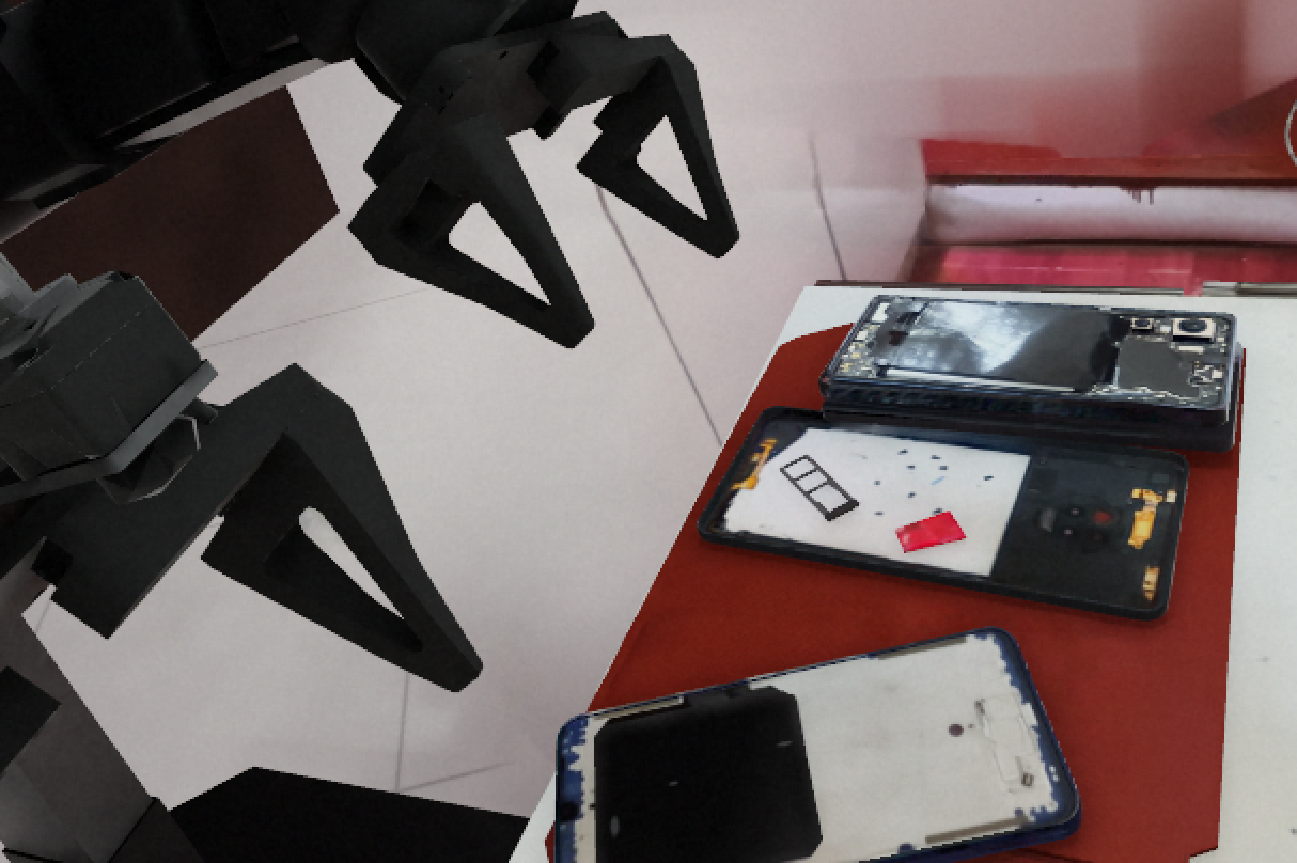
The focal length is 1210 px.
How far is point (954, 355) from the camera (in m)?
0.54
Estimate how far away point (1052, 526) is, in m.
0.46
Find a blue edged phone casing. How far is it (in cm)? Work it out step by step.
Location: (744, 829)
Edges: (555, 830), (1051, 727)
Size in the image = √((1051 - 555)² + (830 - 727)²) = 507 px
Real size ≈ 16.1 cm
Distance = focal length · real size / size in the image = 1210 · 16.1 / 507 = 38.4 cm
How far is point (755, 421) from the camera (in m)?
0.55
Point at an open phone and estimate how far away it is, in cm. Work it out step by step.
Location: (1182, 362)
Edges: (837, 351), (1239, 383)
Size in the image = √((1239 - 837)² + (383 - 351)²) = 403 px
Real size ≈ 16.7 cm
Distance = focal length · real size / size in the image = 1210 · 16.7 / 403 = 50.1 cm
